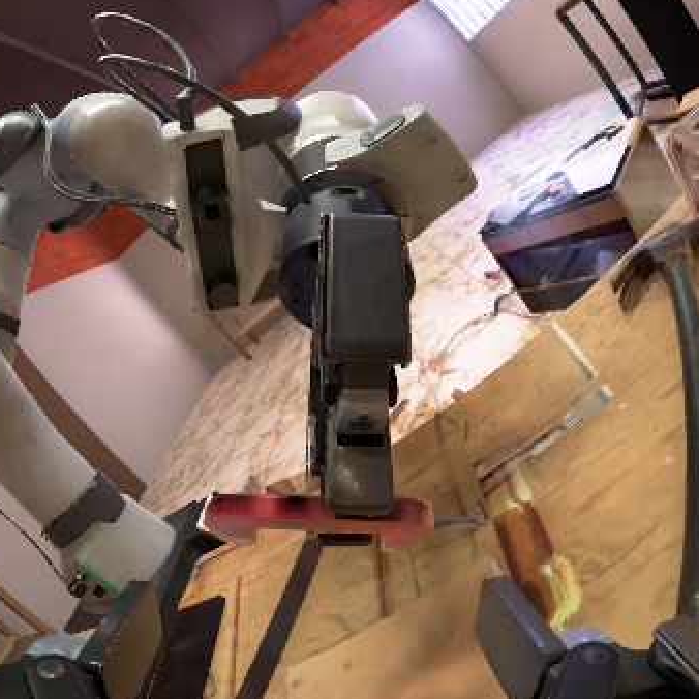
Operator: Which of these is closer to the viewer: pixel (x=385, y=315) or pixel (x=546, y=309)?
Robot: pixel (x=385, y=315)
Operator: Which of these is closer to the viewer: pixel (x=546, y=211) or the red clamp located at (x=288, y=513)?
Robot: the red clamp located at (x=288, y=513)
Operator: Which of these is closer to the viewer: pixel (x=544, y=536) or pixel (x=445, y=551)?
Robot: pixel (x=544, y=536)
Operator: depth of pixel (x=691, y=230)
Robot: 26.0 centimetres
